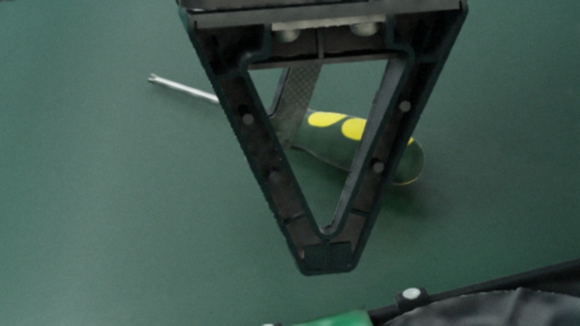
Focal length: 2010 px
Work out how far pixel 204,128 is from the camera's viewpoint.
Roughly 78.0 centimeters.
Which lies at a shorter distance from the camera: pixel 553,59 or pixel 224,285?
Pixel 224,285 is closest.
Please determine how far apart pixel 553,59 and pixel 224,285 are.
It comes to 18.5 centimeters.
Let me know whether pixel 286,266 is farther from the camera than 200 centimeters.
no
Tell me how far into the scene pixel 126,34 sits, measured from the camera.
The depth is 87.4 centimeters.
Pixel 102,122: less than 50 centimeters from camera?
no
What's the z-distance of pixel 114,69 from the camera?
Approximately 84.3 centimeters.
